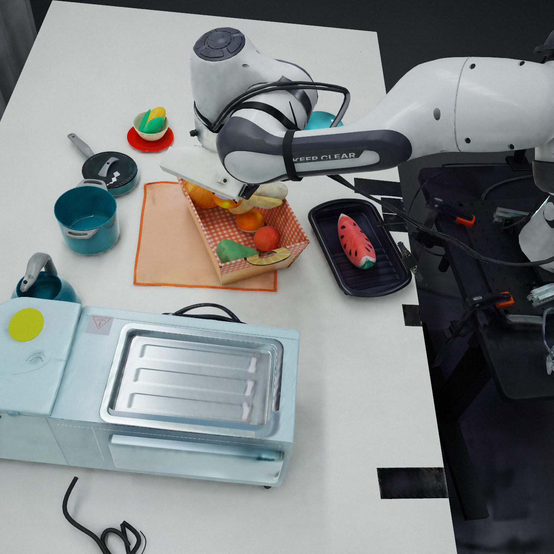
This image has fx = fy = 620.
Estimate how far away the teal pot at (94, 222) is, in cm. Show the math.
Physical size ≈ 13.7 cm
Edges: (77, 185), (100, 252)
Size in the image = √((100 - 77)² + (252 - 185)²) = 71 px
Distance = focal length × physical size / size in the image = 620 × 13.7 / 71 = 119.6 cm
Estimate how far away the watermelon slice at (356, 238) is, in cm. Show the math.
Physical size ≈ 5.2 cm
Edges: (342, 248), (364, 234)
Size in the image = √((364 - 342)² + (248 - 234)²) = 26 px
Distance = focal length × physical size / size in the image = 620 × 5.2 / 26 = 124.0 cm
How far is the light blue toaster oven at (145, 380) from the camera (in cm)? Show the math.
Physical size ≈ 22.5 cm
Edges: (135, 472), (153, 313)
Size in the image = √((153 - 135)² + (472 - 313)²) = 160 px
Distance = focal length × physical size / size in the image = 620 × 22.5 / 160 = 87.2 cm
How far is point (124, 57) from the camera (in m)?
1.591
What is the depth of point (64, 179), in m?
1.314
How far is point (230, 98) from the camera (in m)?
0.846
